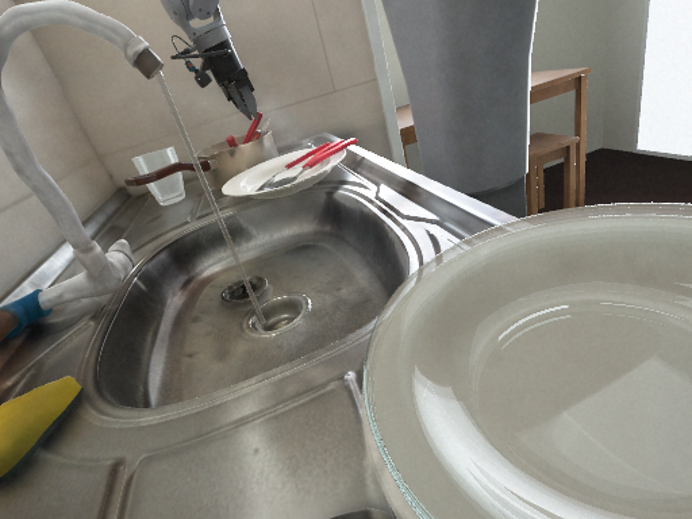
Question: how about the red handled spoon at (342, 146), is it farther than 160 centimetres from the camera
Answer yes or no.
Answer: No

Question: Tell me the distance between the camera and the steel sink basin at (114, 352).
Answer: 40.2 centimetres

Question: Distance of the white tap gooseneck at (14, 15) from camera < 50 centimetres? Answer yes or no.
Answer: Yes

